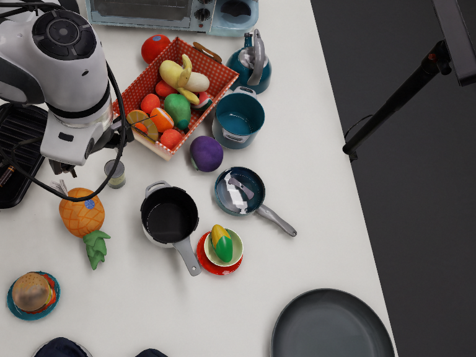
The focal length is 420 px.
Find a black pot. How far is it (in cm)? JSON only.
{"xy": [173, 208], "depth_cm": 92.5}
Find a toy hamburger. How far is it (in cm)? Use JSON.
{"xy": [40, 287], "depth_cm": 78.0}
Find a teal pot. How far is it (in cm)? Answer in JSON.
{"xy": [233, 131], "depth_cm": 103.2}
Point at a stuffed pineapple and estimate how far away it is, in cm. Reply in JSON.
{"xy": [92, 217], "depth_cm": 84.0}
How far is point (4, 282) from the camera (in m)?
0.839
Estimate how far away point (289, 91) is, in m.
1.100
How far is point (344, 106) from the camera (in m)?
2.049
